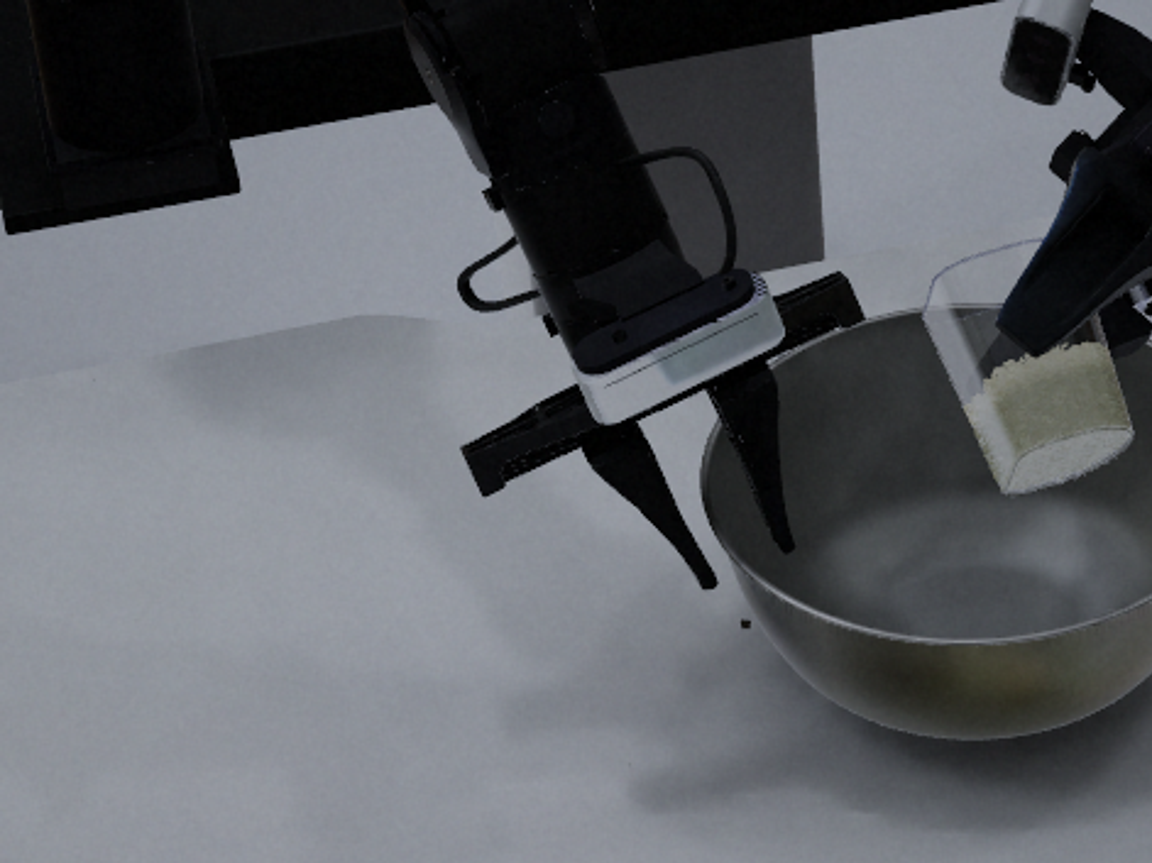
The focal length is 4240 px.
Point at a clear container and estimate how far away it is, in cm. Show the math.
Position in the image: (1026, 411)
Endpoints: (958, 397), (1102, 331)
Span in the image = sqrt((1102 - 958)^2 + (397 - 331)^2) = 158 px
Real span ≈ 6.2 cm
Depth = focal length * real span / span in the image = 4240 * 6.2 / 158 = 166.4 cm
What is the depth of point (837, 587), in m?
1.763
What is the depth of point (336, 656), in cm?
175.7
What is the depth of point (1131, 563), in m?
1.758
